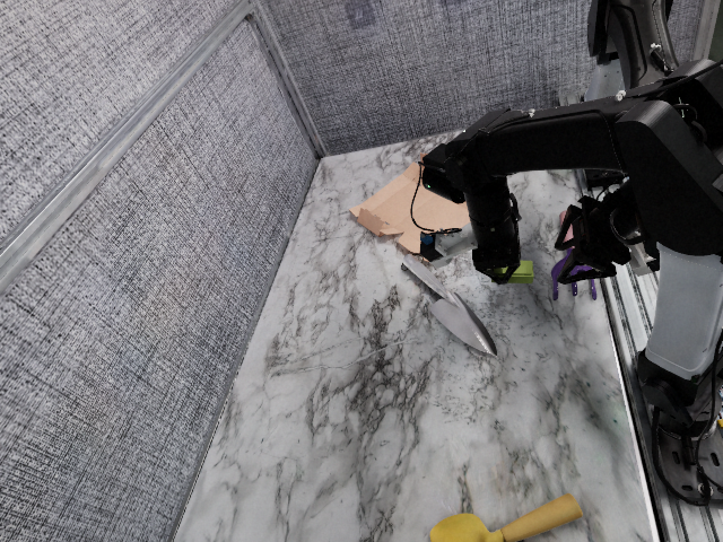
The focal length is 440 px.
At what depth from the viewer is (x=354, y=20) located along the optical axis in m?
1.136

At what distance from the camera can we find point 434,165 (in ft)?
2.025

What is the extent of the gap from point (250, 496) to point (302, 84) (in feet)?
3.568

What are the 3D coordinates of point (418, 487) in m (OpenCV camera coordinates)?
(0.085, 0.322, 0.653)

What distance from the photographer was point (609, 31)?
590 mm

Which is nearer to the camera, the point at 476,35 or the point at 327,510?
the point at 327,510

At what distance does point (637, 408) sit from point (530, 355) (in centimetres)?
16.4

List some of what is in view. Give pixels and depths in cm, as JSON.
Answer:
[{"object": "silver metal garden trowel", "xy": [456, 322], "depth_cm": 80.5}]

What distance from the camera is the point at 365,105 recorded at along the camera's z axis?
1.313m

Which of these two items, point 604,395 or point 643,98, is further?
point 604,395

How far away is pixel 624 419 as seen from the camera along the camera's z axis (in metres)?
0.623

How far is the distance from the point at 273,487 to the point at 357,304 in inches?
14.98

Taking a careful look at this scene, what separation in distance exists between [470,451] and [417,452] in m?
0.082

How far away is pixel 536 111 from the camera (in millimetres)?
460

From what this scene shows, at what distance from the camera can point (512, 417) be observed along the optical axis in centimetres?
67.6

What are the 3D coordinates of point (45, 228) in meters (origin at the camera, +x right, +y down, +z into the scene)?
(-0.422, -0.057, 0.585)

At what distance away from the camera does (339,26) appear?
3.783 ft

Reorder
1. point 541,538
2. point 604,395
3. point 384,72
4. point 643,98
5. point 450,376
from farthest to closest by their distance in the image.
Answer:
point 384,72
point 450,376
point 604,395
point 541,538
point 643,98
